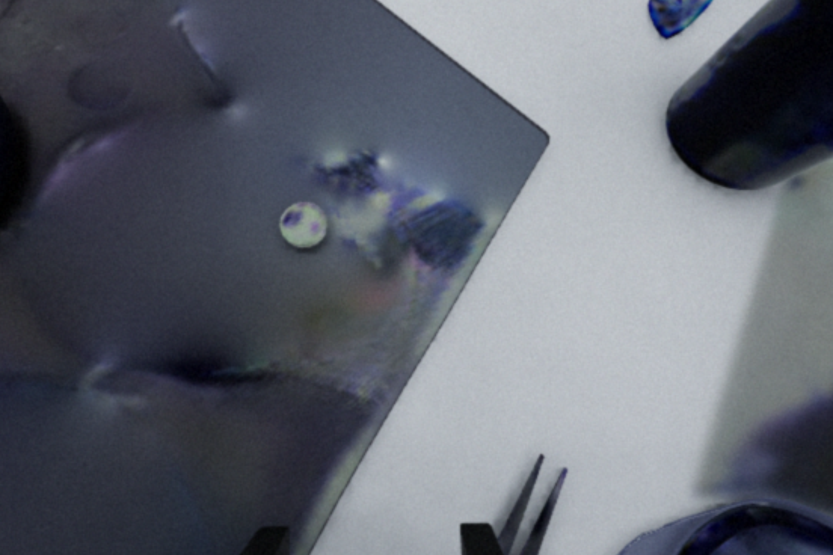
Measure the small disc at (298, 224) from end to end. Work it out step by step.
Real size: about 2.0 cm
Edges: (281, 224), (327, 224)
Size in pixels = 327 - 281 = 46 px
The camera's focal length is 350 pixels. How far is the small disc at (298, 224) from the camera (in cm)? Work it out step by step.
Distance from the camera = focal length * real size / size in pixels = 350 * 2.0 / 46 = 15.2 cm
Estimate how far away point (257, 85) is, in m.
0.174
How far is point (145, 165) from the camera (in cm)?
16.2
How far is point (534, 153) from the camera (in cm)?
16.8
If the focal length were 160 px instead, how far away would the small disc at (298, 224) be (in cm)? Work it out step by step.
Distance from the camera = focal length * real size / size in pixels = 160 * 2.0 / 46 = 7.0 cm
